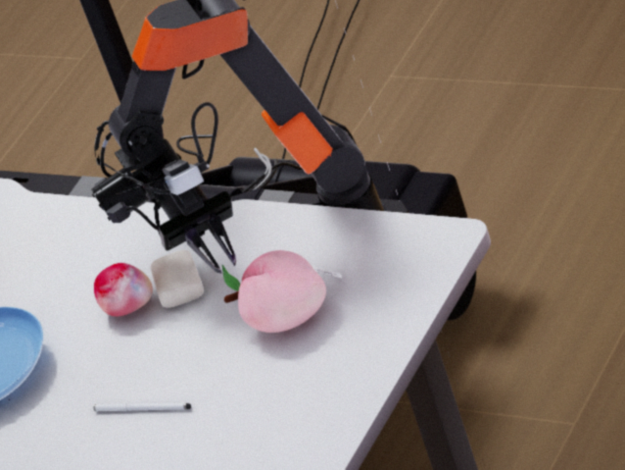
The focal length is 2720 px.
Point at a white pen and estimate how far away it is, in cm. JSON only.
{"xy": [131, 406], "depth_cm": 357.3}
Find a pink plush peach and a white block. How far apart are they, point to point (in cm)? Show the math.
Pink plush peach: pixel (290, 293), depth: about 356.9 cm
White block: pixel (174, 276), depth: about 373.2 cm
Offset across the image: about 15.7 cm
Depth offset = 373.2 - 356.9 = 16.3 cm
Distance = sqrt(offset across the image^2 + depth offset^2) = sqrt(15.7^2 + 16.3^2) = 22.6 cm
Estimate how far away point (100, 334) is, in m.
3.728
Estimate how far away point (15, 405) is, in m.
3.658
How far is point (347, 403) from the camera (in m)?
3.466
